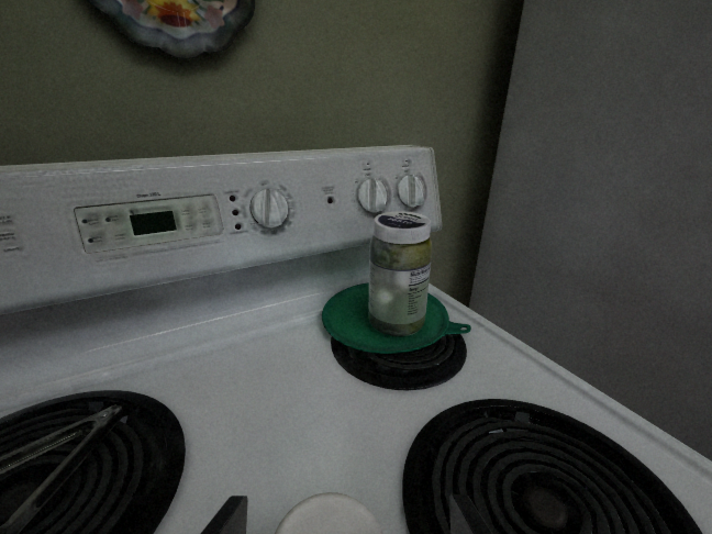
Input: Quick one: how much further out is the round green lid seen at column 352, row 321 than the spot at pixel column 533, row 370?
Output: The round green lid seen at column 352, row 321 is 7.3 centimetres farther back.
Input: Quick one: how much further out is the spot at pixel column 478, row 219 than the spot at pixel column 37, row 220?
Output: The spot at pixel column 478, row 219 is 54.7 centimetres farther back.
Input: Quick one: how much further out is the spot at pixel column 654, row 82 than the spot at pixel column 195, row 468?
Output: The spot at pixel column 654, row 82 is 16.9 centimetres farther back.
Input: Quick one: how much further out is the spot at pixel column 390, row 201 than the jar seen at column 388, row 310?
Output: The spot at pixel column 390, row 201 is 8.7 centimetres farther back.
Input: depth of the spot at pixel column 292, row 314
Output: Roughly 57.2 centimetres.
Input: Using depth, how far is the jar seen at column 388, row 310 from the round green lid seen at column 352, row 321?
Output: Roughly 7.9 centimetres in a straight line.
